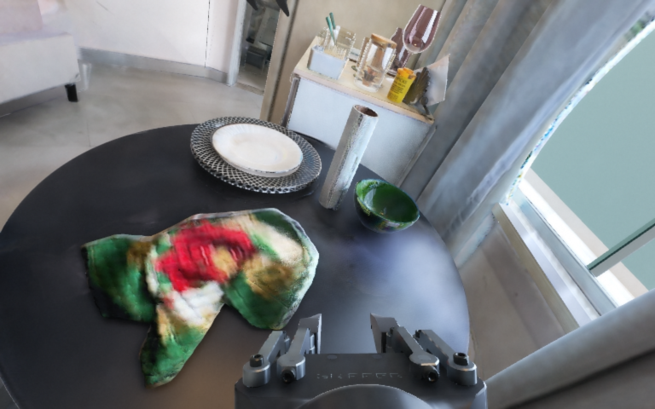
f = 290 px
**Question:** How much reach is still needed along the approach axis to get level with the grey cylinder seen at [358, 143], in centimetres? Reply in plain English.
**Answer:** Along the tool axis, the grey cylinder seen at [358, 143] sits beyond the tool tip by 25.7 centimetres.

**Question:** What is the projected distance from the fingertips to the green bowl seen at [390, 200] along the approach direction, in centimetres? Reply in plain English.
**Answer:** Counting only the direction the gripper points, the green bowl seen at [390, 200] is ahead of the jaw tips by 38.9 centimetres.

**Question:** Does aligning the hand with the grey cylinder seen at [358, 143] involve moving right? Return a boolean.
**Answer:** true

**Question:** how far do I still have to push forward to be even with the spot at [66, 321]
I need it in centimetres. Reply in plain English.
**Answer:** Measured along the approach axis, the fingertips are short of the spot at [66, 321] by 7.5 centimetres.

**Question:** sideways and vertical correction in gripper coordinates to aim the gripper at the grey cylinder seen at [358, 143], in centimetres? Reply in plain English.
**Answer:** To center the grey cylinder seen at [358, 143] on the tool axis, the gripper moves 3.7 centimetres right and 21.3 centimetres up.

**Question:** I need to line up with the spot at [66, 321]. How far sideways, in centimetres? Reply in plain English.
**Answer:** Centering the tool tip on the spot at [66, 321] calls for a sideways translation of 28.5 centimetres left.

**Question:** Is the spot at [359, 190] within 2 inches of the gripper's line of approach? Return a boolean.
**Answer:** false

